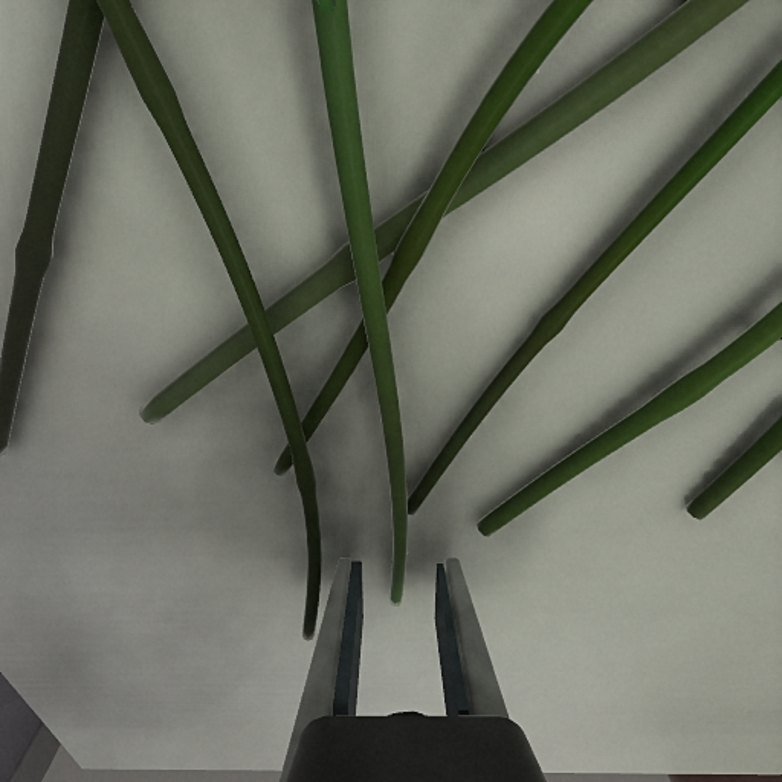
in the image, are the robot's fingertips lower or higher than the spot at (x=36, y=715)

higher

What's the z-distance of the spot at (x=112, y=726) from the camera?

around 203 mm

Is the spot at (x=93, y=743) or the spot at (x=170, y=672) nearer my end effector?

the spot at (x=170, y=672)

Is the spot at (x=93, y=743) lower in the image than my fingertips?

yes

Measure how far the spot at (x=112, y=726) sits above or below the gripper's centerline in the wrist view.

down: 119 mm

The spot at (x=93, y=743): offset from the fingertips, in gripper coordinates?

left: 153 mm; down: 139 mm; forward: 48 mm

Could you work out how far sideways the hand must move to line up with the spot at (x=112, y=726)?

left: 136 mm

